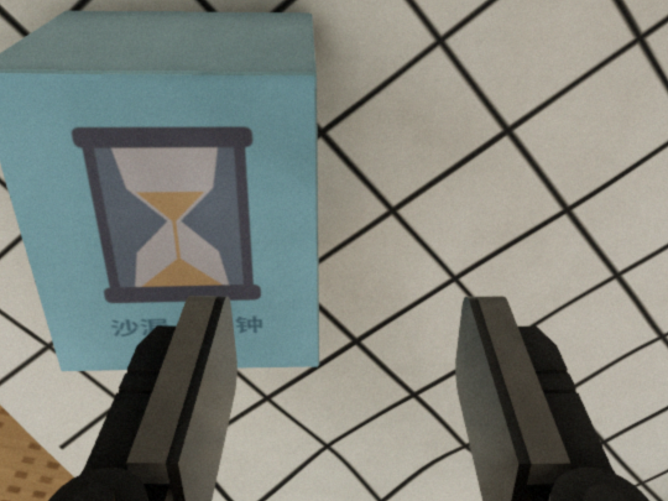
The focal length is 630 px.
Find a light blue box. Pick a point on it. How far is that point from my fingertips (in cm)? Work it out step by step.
Where the fingertips would meet: pixel (346, 353), depth: about 11.3 cm
Light blue box: pixel (220, 181), depth: about 14.6 cm
Forward = object depth - fingertip depth = 14.6 - 11.3 = 3.3 cm
Right of the fingertips: about -2.9 cm
Down from the fingertips: about -3.2 cm
Distance = sqrt(forward^2 + right^2 + down^2) = sqrt(3.3^2 + (-2.9)^2 + (-3.2)^2) = 5.4 cm
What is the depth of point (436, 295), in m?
0.239
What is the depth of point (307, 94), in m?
0.136
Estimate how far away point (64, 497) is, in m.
0.075
